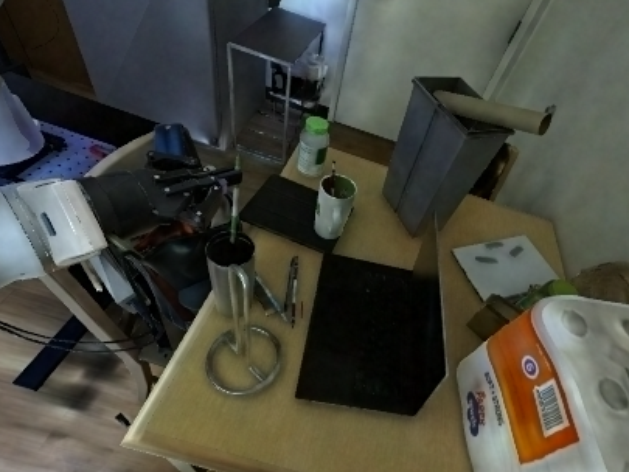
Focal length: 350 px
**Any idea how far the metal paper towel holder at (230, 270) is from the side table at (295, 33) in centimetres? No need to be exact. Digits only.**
197

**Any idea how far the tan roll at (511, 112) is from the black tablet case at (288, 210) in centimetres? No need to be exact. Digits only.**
57

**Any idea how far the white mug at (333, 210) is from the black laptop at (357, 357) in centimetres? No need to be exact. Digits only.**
32

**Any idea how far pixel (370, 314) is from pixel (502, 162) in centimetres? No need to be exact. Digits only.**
81

